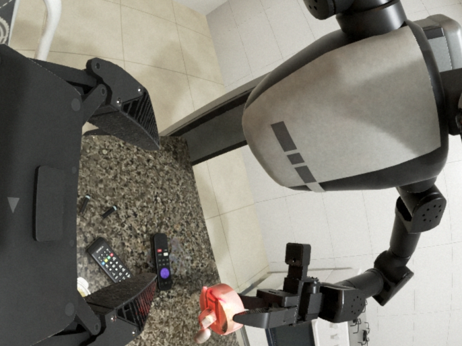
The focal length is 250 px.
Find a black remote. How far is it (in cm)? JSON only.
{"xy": [162, 276], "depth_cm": 54.4}
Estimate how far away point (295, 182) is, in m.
0.455
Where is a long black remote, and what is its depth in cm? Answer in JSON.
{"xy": [112, 268], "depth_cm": 45.0}
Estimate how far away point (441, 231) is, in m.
1.409
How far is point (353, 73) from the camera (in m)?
0.268
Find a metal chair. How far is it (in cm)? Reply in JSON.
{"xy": [50, 22], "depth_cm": 25.0}
